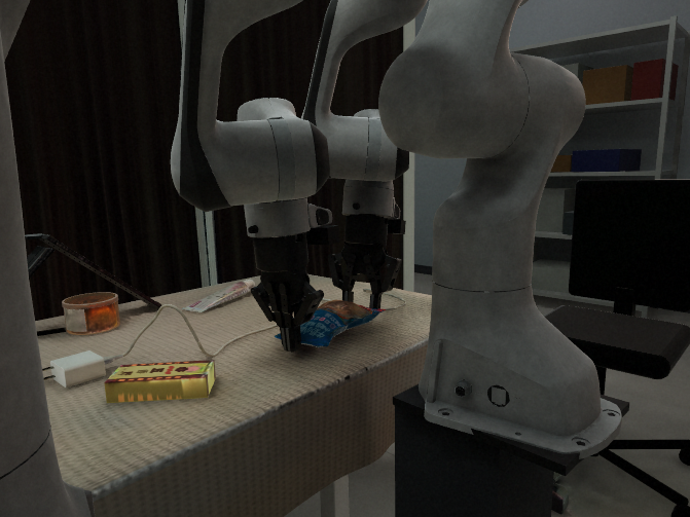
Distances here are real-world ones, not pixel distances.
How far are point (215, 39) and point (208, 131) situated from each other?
92mm

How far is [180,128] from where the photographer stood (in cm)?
53.5

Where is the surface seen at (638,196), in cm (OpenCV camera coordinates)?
(100.1, -21.0, 171.9)

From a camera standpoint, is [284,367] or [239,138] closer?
[239,138]

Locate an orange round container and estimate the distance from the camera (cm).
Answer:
(75, 321), 85.8 cm

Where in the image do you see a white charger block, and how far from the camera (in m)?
(72, 373), 0.651 m

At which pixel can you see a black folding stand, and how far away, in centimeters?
[41,252], 85.5 centimeters

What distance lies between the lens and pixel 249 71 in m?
1.529

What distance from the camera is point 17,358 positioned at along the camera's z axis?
0.751 feet

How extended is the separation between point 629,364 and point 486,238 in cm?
116.7

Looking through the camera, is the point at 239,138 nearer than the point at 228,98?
Yes

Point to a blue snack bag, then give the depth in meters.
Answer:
[337, 322], 0.785 meters

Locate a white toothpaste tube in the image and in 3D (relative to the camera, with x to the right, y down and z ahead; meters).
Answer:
(234,288), at (-0.235, 0.064, 1.076)

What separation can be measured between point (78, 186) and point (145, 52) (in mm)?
425

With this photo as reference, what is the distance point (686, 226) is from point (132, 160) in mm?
1717

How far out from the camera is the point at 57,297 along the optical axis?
121.1 cm

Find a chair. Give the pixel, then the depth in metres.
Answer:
(612, 260), 1.802 metres

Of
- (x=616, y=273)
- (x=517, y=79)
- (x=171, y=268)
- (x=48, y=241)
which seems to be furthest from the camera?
(x=616, y=273)

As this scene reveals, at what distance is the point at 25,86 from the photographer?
1.122 metres

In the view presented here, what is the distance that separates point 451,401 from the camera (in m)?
0.549

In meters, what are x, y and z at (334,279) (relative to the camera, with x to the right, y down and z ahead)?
(-0.018, 0.037, 0.901)

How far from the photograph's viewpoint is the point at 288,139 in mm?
567

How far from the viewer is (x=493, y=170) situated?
1.827 ft
